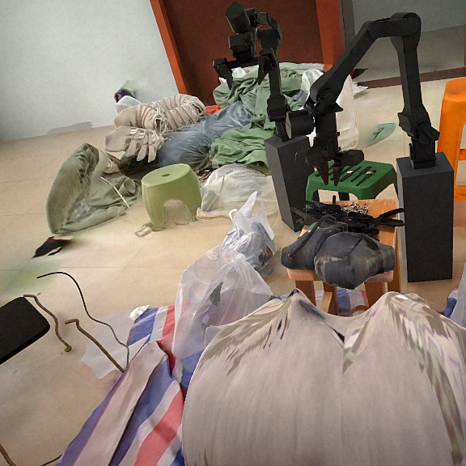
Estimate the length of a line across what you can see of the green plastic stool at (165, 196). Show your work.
Actual span ≈ 29.1 cm
Opposite edges: (144, 203), (201, 187)
Apparent span = √((201 − 144)² + (203 − 187)²) = 59 px
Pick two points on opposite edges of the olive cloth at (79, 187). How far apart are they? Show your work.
Actual span ≈ 37.4 cm
Opposite edges: (62, 163), (104, 222)
Apparent span = √((104 − 62)² + (222 − 163)²) = 72 px
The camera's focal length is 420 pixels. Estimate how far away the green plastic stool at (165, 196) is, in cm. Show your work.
Distance = focal length × actual span / apparent span = 420 × 29.1 / 59 = 207.2 cm
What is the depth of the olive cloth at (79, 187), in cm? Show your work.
Distance = focal length × actual span / apparent span = 420 × 37.4 / 72 = 218.2 cm
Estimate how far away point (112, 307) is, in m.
1.620
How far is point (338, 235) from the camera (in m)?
0.898
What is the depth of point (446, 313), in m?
1.193
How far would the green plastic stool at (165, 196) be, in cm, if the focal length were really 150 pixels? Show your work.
Distance = focal length × actual span / apparent span = 150 × 29.1 / 59 = 74.0 cm
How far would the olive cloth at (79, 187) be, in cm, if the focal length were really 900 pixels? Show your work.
Distance = focal length × actual span / apparent span = 900 × 37.4 / 72 = 467.5 cm
